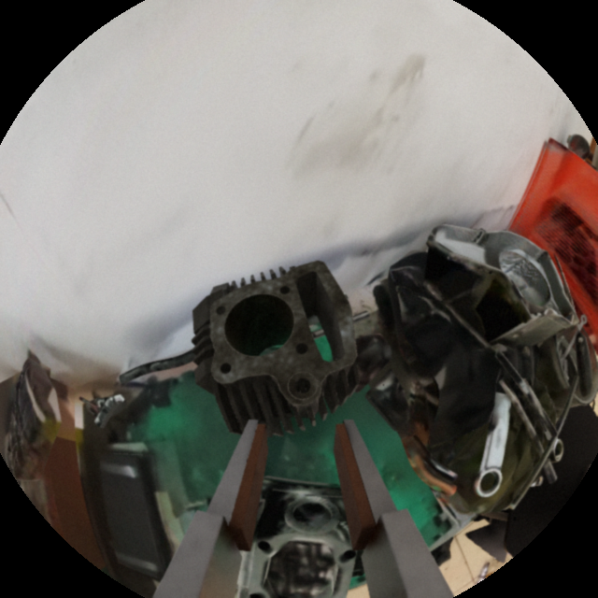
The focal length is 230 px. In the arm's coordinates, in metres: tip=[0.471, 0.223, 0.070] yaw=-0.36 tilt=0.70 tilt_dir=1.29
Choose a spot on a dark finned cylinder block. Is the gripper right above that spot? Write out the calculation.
Dark finned cylinder block: pixel (236, 365)
Going straight down, the gripper lands at: (310, 441)
Error right in the picture ≈ -0.048 m
Error up in the picture ≈ 0.050 m
Picture right, in the arm's axes = (cos(yaw), sin(yaw)) = (cos(-0.36), sin(-0.36)) = (0.936, -0.352)
Picture up, in the arm's axes = (-sin(yaw), cos(yaw)) = (0.352, 0.936)
Move = error right * picture right + error up * picture up = -0.048 * (0.936, -0.352) + 0.050 * (0.352, 0.936) = (-0.027, 0.064) m
New position = tip + move = (0.471, 0.223) + (-0.027, 0.064) = (0.444, 0.287) m
Distance to move = sqrt((-0.027)^2 + 0.064^2) = 0.069 m
Lined up (within 0.02 m)? 0.069 >= 0.02, so no
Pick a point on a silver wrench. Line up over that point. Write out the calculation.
Silver wrench: pixel (501, 399)
Going straight down, the gripper lands at: (310, 441)
Error right in the picture ≈ 0.207 m
Error up in the picture ≈ 0.007 m
Picture right, in the arm's axes = (cos(yaw), sin(yaw)) = (cos(-0.36), sin(-0.36)) = (0.936, -0.352)
Picture up, in the arm's axes = (-sin(yaw), cos(yaw)) = (0.352, 0.936)
Move = error right * picture right + error up * picture up = 0.207 * (0.936, -0.352) + 0.007 * (0.352, 0.936) = (0.196, -0.066) m
New position = tip + move = (0.471, 0.223) + (0.196, -0.066) = (0.667, 0.157) m
Distance to move = sqrt(0.196^2 + (-0.066)^2) = 0.207 m
Lined up before the move (within 0.02 m)? 0.207 >= 0.02, so no
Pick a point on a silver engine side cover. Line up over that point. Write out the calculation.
Silver engine side cover: pixel (513, 265)
Going straight down, the gripper lands at: (310, 441)
Error right in the picture ≈ 0.280 m
Error up in the picture ≈ 0.158 m
Picture right, in the arm's axes = (cos(yaw), sin(yaw)) = (cos(-0.36), sin(-0.36)) = (0.936, -0.352)
Picture up, in the arm's axes = (-sin(yaw), cos(yaw)) = (0.352, 0.936)
Move = error right * picture right + error up * picture up = 0.280 * (0.936, -0.352) + 0.158 * (0.352, 0.936) = (0.318, 0.049) m
New position = tip + move = (0.471, 0.223) + (0.318, 0.049) = (0.789, 0.272) m
Distance to move = sqrt(0.318^2 + 0.049^2) = 0.322 m
Lined up before the move (within 0.02 m)? 0.322 >= 0.02, so no
